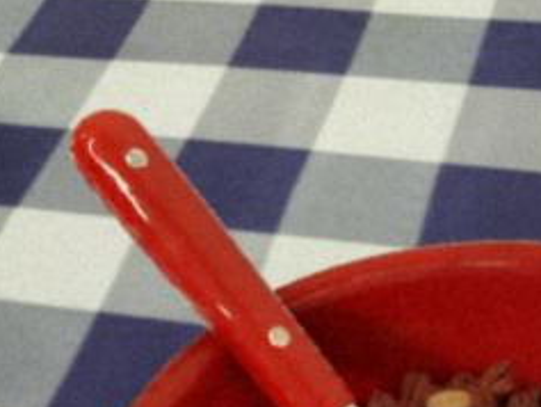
Give me the depth of the spot at pixel (220, 360). Answer in inches.
13.3 inches
Is the red-handled utensil near (172, 209) less than 30 inches away from where the picture was taken?
yes
Which object, the spot at pixel (167, 286) or the spot at pixel (482, 337), has more distance to the camera?
the spot at pixel (167, 286)
How far from the red-handled utensil near (172, 209) is the spot at pixel (503, 40) in inches?
8.9 inches
How far does the spot at pixel (503, 40) lie from the point of view of this shot in inches?
21.3 inches
